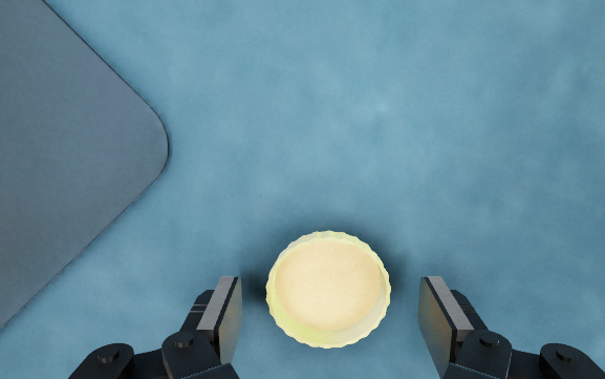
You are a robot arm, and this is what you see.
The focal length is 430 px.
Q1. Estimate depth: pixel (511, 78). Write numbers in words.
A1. Fifteen centimetres.

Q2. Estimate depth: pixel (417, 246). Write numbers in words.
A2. Seventeen centimetres.

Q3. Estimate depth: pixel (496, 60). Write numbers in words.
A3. Fifteen centimetres.

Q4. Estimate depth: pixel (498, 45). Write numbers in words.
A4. Fifteen centimetres.

